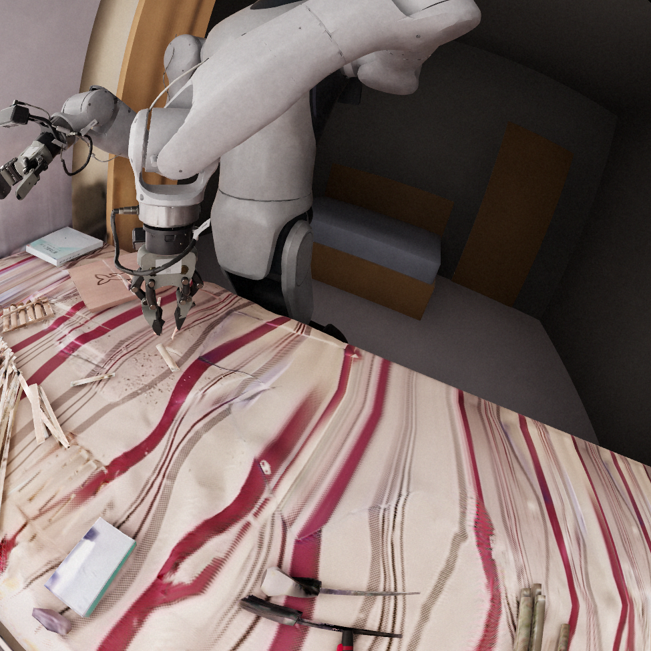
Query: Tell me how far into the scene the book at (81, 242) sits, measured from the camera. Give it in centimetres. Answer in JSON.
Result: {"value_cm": 61.5}
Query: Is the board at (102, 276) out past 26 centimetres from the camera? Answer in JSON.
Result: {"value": true}
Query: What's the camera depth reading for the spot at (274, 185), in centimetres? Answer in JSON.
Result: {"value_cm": 60.4}
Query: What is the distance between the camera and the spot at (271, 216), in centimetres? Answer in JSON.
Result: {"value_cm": 63.1}
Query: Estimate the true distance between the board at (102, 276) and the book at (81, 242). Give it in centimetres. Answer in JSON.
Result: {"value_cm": 19.7}
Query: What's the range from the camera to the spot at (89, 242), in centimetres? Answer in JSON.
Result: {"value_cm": 62.5}
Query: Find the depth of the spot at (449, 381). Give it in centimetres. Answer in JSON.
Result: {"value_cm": 184.2}
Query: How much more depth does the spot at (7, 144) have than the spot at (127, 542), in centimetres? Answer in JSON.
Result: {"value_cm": 19.8}
